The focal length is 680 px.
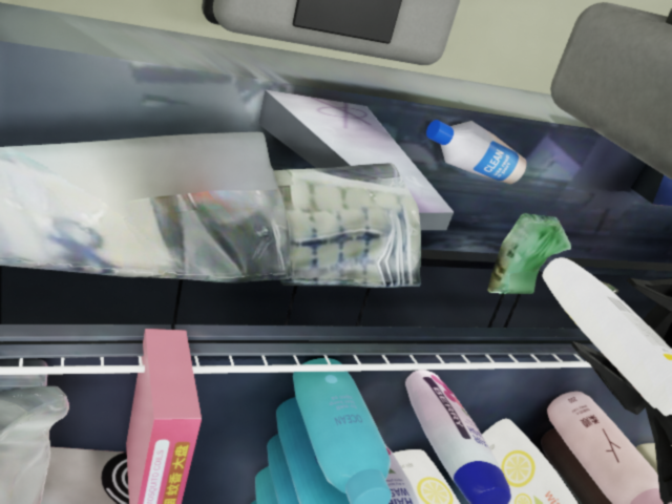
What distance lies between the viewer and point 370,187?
91.6 cm

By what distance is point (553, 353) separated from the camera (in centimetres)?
76.8

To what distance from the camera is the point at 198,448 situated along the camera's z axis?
2.309 ft

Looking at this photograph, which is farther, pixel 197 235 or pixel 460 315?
pixel 460 315

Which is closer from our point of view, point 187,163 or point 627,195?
point 187,163

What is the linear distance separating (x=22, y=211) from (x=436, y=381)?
1.614ft

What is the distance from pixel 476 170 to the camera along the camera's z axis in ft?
4.740

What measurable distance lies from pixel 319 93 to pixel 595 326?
84.0cm

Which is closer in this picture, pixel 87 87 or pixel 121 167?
pixel 121 167

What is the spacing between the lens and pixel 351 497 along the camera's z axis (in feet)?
1.840

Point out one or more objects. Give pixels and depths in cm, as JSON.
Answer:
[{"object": "pink bottle", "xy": [580, 435], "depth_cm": 78.5}, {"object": "package", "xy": [51, 392], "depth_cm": 55.4}, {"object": "pink box", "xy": [162, 407], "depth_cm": 52.6}, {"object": "white bottle", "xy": [580, 292], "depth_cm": 60.1}]

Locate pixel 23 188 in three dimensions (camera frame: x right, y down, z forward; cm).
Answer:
(-35.2, -7.2, 76.9)

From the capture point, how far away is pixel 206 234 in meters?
0.812

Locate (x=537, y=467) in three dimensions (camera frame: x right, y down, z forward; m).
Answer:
(0.224, 0.240, 0.760)

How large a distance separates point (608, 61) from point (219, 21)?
2.837 ft

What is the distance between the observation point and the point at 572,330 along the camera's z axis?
802 mm

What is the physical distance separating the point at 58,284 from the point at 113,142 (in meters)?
0.476

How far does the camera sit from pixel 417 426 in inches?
31.10
